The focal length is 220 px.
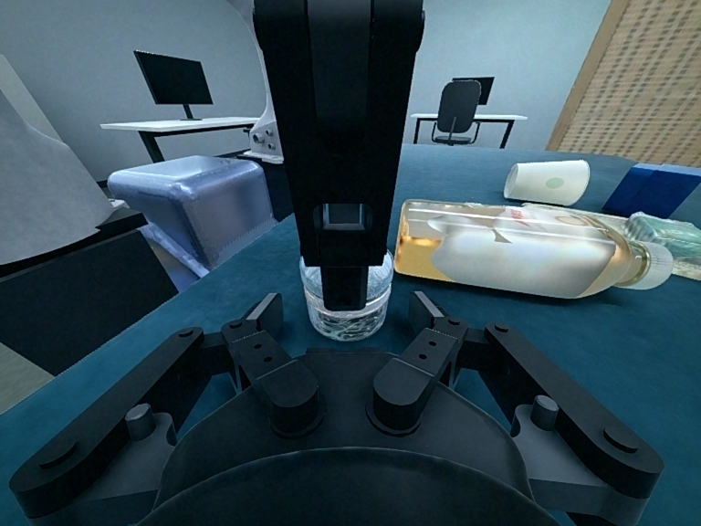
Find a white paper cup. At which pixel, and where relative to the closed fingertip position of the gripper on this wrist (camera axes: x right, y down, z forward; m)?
(547, 180), offset (0.289, -0.147, 0.165)

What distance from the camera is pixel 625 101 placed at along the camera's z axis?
65.1cm

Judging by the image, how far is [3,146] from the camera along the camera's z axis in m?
0.189

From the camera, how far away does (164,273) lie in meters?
0.313

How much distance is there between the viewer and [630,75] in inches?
24.53

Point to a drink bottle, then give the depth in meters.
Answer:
(465, 257), 0.163 meters

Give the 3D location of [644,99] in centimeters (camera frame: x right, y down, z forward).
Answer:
(86.0, -47.6, 63.6)

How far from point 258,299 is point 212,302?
36 mm

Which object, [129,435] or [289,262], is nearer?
[129,435]

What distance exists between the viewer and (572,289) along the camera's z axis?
0.158 m

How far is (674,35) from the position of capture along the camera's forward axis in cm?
56.4

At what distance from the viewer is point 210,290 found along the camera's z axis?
0.603 feet

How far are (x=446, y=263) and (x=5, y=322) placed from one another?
15.79 inches

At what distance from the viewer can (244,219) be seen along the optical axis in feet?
1.488

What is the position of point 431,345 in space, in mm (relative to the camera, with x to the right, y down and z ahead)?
(28, 29, 76)

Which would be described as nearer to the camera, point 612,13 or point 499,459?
point 499,459

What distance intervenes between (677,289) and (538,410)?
26.1 centimetres

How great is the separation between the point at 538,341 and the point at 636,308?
0.331 feet

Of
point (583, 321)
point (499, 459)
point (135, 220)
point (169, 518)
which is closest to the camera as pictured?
point (169, 518)
